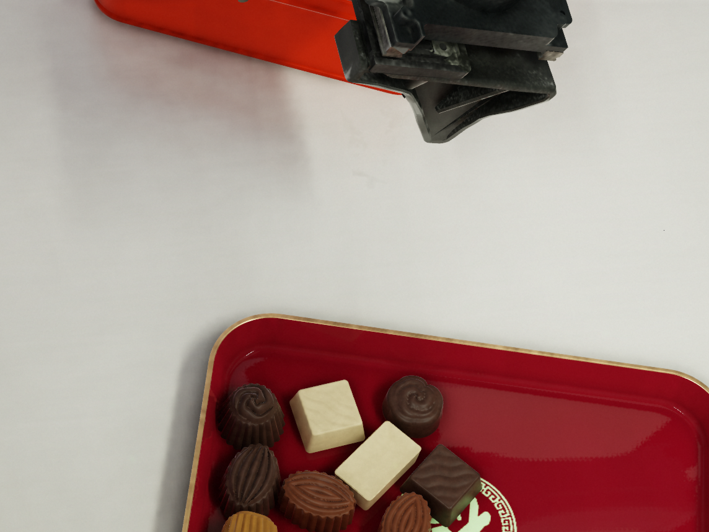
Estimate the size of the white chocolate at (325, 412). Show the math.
Physical size ≈ 2.9 cm
Endpoints: (319, 385), (334, 447)
Apparent size = √((334 - 319)² + (447 - 385)²) = 64 px
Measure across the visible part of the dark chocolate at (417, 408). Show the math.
Physical size ≈ 2.8 cm
Endpoints: (389, 388), (439, 424)
Apparent size = √((439 - 389)² + (424 - 388)²) = 62 px
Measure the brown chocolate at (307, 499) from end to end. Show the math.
Physical size ≈ 3.4 cm
Endpoints: (279, 494), (354, 510)
Apparent size = √((354 - 279)² + (510 - 494)²) = 77 px
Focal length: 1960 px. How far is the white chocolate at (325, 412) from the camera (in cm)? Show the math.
Depth = focal length · physical size / apparent size = 1960 · 2.9 / 64 = 88.8 cm
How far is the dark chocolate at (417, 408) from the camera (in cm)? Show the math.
Depth = focal length · physical size / apparent size = 1960 · 2.8 / 62 = 88.5 cm
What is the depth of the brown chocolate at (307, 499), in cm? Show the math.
Depth = focal length · physical size / apparent size = 1960 · 3.4 / 77 = 86.5 cm
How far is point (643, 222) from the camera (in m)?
0.978
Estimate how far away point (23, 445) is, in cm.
87.9
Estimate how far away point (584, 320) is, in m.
0.945
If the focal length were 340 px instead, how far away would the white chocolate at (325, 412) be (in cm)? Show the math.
Depth = focal length · physical size / apparent size = 340 · 2.9 / 64 = 15.4 cm
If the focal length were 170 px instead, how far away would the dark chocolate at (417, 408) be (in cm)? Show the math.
Depth = focal length · physical size / apparent size = 170 · 2.8 / 62 = 7.7 cm
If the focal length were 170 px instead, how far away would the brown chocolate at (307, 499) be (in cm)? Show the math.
Depth = focal length · physical size / apparent size = 170 · 3.4 / 77 = 7.5 cm
